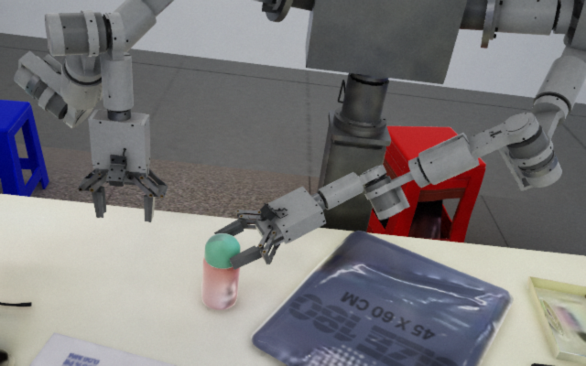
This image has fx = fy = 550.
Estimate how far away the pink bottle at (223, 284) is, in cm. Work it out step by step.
Actual span ≈ 7.5 cm
Endpoints: (201, 282), (238, 286)
Span in the image = √((238 − 201)² + (286 − 282)²) = 37 px
Distance = focal length × actual span ÷ span in the image = 550 × 7.5 ÷ 37 = 111.5 cm
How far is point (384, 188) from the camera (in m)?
1.116
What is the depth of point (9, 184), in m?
2.409
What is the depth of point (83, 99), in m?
0.941
